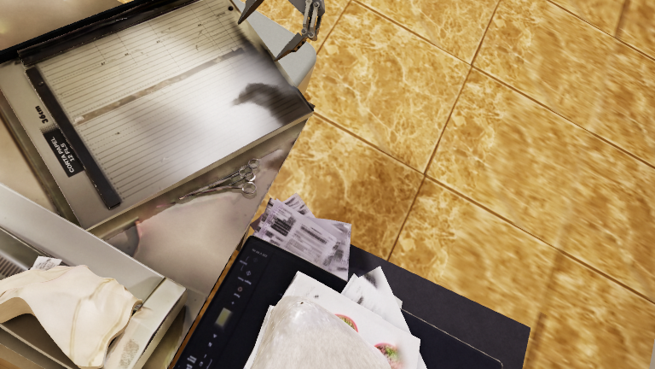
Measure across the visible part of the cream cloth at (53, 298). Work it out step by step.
True size ≈ 15.6 cm
Endpoints: (12, 275), (118, 335)
Apparent size = √((118 - 12)² + (335 - 275)²) = 122 px
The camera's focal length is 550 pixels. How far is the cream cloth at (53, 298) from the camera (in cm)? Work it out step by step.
Depth = focal length · true size / apparent size = 550 · 15.6 / 122 = 70.3 cm
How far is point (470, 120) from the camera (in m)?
2.144
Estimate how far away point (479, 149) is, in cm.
210.3
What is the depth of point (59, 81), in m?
0.937
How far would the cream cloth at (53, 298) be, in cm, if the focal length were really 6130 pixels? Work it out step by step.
Depth = focal length · true size / apparent size = 6130 · 15.6 / 122 = 783.8 cm
